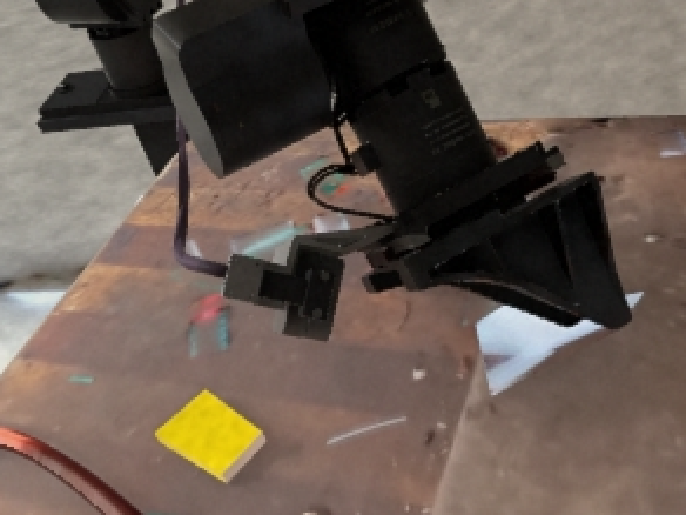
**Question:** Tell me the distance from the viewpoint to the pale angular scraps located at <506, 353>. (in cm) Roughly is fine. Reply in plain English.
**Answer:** Approximately 40 centimetres.

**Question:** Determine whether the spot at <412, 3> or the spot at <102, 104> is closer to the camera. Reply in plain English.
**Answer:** The spot at <412, 3> is nearer.

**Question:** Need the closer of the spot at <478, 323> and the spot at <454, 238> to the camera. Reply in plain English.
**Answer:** I'd say the spot at <454, 238>.

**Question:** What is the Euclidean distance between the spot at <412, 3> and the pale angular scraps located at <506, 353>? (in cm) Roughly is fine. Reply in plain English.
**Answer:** Roughly 19 centimetres in a straight line.

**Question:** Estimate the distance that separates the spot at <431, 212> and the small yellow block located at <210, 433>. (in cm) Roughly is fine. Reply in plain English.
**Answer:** The distance is about 17 centimetres.

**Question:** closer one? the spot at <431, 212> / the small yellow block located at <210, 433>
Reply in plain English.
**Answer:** The nearer one is the spot at <431, 212>.

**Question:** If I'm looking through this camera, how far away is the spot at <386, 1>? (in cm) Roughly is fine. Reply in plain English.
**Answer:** Approximately 33 centimetres.

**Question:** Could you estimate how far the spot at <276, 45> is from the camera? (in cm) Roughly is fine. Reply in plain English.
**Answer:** Roughly 32 centimetres from the viewpoint.

